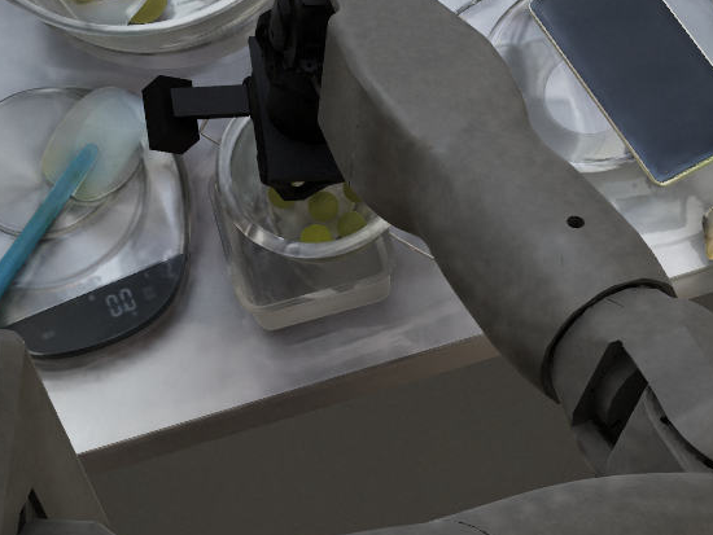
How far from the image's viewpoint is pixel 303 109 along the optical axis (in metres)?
3.152

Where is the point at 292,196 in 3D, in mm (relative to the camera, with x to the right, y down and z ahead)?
(-41, -46, 3276)

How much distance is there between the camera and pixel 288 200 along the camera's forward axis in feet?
10.772

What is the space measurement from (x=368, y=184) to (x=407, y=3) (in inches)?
4.46

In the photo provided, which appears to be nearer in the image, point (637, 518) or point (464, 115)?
point (637, 518)

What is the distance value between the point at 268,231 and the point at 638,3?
11.51 inches

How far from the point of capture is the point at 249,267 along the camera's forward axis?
3.373 m

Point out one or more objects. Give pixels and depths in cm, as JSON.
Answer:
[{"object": "black phone", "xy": [602, 22], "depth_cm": 336.1}, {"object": "spatula", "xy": [97, 121], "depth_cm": 338.8}]

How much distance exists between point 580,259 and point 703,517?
0.241 meters

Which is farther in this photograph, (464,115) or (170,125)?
(170,125)

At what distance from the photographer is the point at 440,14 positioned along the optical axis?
3035 millimetres

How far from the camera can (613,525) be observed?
2634 millimetres

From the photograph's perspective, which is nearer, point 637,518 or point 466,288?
point 637,518

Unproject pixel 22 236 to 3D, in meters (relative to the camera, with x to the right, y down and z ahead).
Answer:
(-0.220, -0.021, 3.355)

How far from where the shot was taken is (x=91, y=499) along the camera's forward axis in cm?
264.3

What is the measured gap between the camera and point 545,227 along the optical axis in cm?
290.0

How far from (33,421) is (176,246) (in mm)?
883

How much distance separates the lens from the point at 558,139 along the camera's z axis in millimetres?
3377
